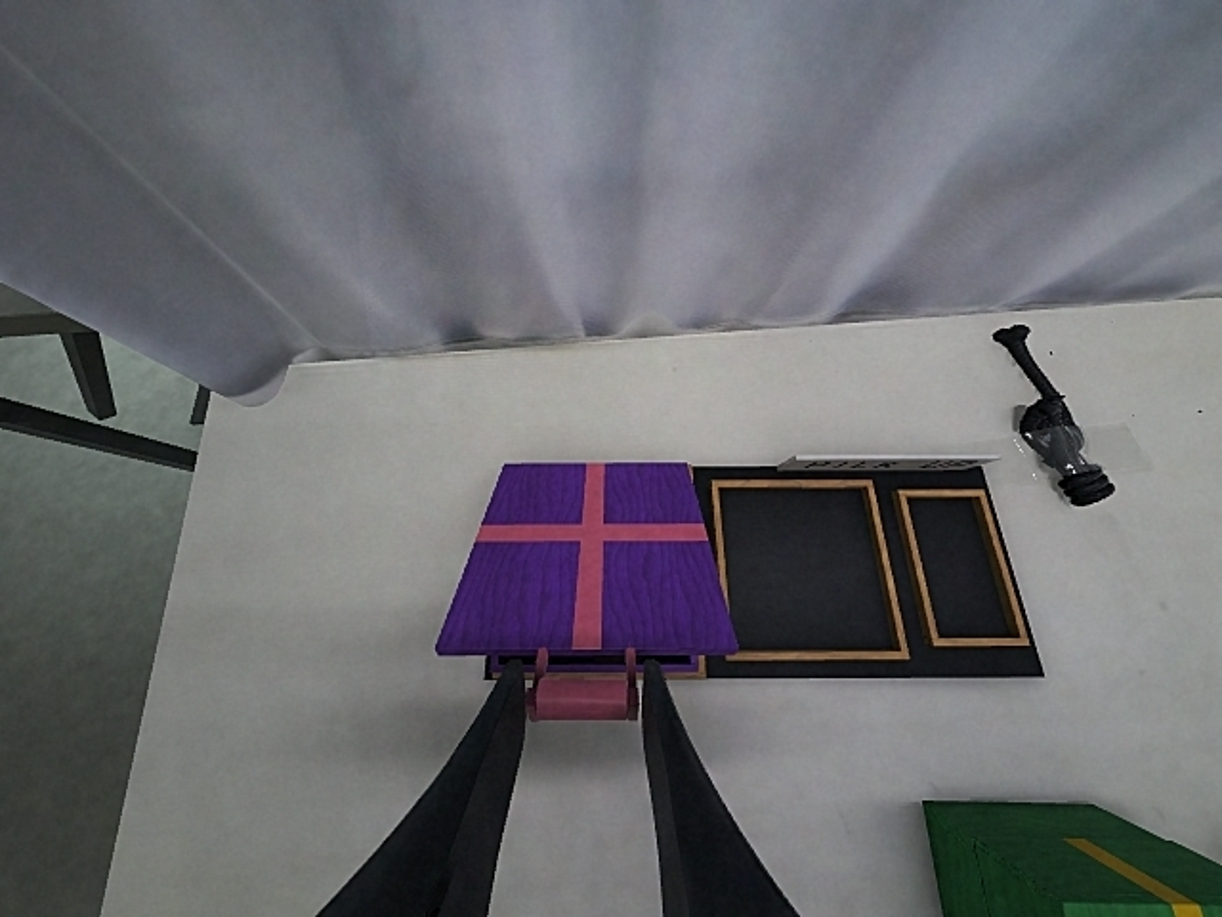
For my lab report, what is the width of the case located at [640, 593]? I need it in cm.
It's about 10.3 centimeters across.
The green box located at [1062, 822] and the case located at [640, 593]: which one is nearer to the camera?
It looks like the case is nearer.
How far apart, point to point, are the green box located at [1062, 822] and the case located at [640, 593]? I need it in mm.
I get 243 millimeters.
